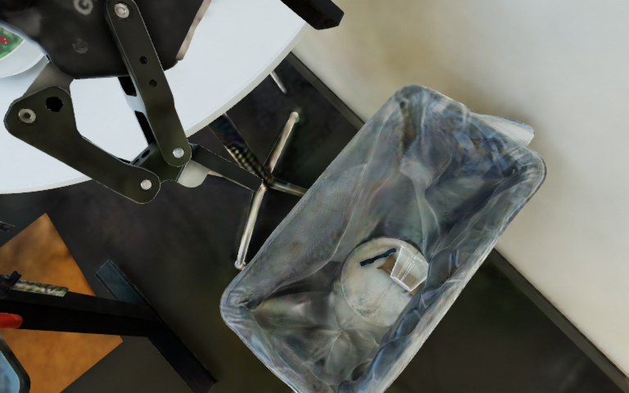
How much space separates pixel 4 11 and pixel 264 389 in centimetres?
137.6

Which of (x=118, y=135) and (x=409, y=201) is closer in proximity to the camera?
(x=118, y=135)

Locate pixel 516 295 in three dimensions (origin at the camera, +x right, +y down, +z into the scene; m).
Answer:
(0.601, 0.296, 1.329)

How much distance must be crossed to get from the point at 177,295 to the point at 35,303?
1.993 ft

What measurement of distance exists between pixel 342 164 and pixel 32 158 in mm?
436

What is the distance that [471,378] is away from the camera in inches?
50.35

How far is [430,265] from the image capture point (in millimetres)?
674

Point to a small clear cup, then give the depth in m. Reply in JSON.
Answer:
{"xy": [408, 277], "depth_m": 0.973}

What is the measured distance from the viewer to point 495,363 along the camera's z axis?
4.205 feet

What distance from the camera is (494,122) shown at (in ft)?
2.350

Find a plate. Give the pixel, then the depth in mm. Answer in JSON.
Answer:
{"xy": [364, 298], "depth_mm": 1037}

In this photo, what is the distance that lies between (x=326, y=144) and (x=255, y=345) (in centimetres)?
101.6

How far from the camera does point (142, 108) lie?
0.182 m

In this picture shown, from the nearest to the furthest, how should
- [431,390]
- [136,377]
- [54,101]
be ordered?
[54,101] < [431,390] < [136,377]

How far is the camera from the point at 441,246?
948 mm

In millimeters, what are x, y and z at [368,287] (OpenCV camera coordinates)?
(126, 215, 1051)

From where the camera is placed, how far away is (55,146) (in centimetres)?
16.4

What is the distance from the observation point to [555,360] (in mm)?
1259

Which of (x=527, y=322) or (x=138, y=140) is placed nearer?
(x=138, y=140)

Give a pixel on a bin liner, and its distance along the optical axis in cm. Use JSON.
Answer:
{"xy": [463, 163], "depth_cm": 75.5}
